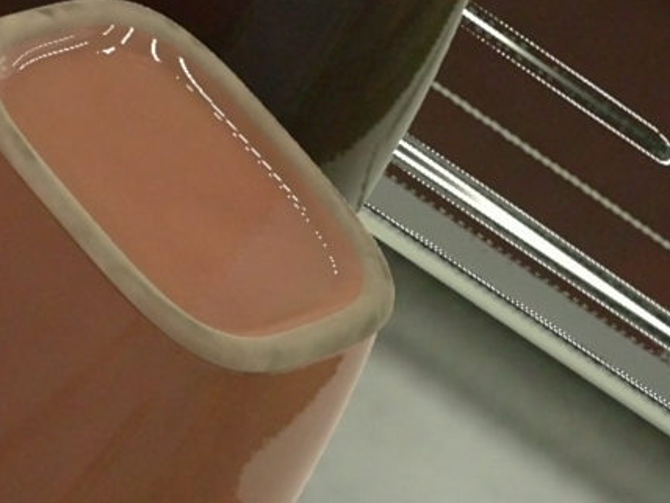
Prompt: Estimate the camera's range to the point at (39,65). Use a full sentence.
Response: By my estimate, the point at (39,65) is 52.3 centimetres from the camera.

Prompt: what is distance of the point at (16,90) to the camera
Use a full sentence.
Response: In this image, the depth of the point at (16,90) is roughly 51.8 centimetres.

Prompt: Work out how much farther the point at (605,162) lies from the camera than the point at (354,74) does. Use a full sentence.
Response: With the point at (354,74) set to zero depth, the point at (605,162) sits at 20.4 centimetres.

